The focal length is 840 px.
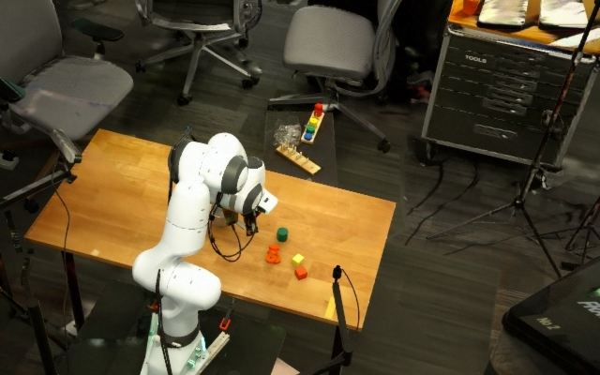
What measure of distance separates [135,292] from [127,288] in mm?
32

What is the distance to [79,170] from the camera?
3.176 meters

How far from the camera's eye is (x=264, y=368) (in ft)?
8.416

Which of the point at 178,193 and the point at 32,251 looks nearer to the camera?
the point at 178,193

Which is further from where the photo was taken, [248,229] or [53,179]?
[248,229]

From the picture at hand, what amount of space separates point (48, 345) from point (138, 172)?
998 millimetres

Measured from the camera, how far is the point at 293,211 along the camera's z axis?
310.1 centimetres

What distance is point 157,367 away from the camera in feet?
7.945

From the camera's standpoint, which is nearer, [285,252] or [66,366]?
[66,366]

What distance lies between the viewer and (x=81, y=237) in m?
2.946

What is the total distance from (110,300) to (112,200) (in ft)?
1.646

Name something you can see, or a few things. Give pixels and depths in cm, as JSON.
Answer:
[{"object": "wooden peg board", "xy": [300, 161], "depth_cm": 362.3}, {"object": "crumpled clear bag", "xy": [284, 133], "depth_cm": 370.1}]

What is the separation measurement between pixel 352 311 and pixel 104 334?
80.1 cm

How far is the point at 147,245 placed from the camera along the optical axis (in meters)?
2.942

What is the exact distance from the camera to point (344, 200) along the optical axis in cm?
315.9

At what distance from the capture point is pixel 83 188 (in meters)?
3.110

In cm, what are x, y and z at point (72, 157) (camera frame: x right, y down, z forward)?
(-68.2, -9.1, 253.2)

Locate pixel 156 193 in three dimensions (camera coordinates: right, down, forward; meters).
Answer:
(-0.532, 0.023, 3.118)
